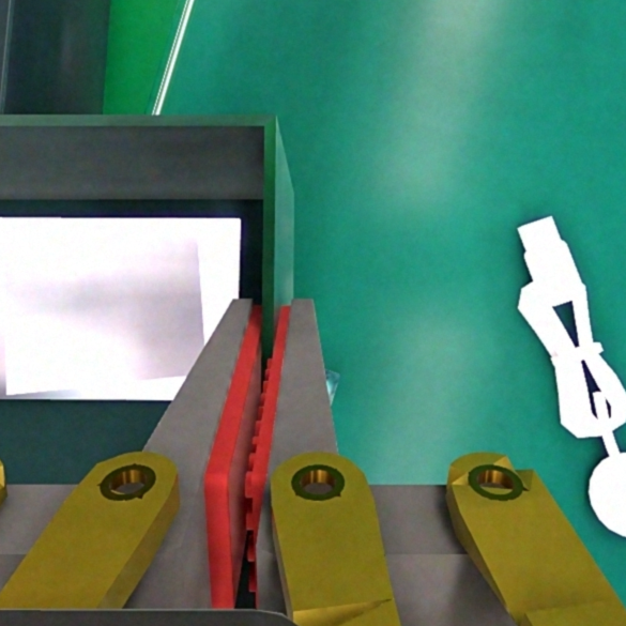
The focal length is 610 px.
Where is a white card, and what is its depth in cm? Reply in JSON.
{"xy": [105, 340], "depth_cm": 17.8}
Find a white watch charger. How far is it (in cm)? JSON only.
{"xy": [624, 483], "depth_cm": 21.3}
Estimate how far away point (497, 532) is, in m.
0.062
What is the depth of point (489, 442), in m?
0.223
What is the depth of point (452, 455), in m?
0.222
